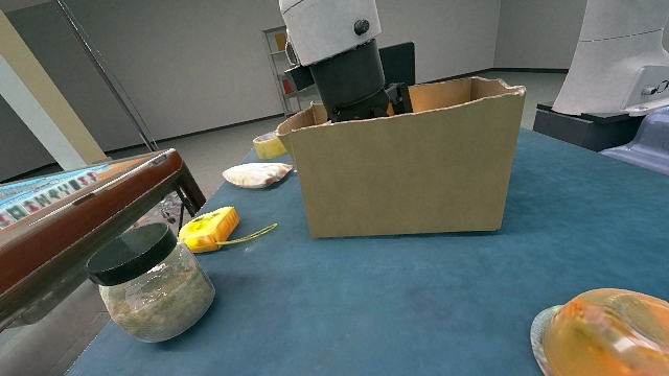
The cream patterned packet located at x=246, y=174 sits 0.505 metres from the camera.
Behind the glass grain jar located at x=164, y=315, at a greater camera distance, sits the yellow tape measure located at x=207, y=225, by 0.142 metres.
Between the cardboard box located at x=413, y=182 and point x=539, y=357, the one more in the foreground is point x=539, y=357.
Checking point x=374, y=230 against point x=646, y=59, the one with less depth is point x=374, y=230.
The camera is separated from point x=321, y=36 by 0.202 metres.
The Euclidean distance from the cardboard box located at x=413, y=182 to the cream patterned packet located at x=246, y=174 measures 0.382 metres.
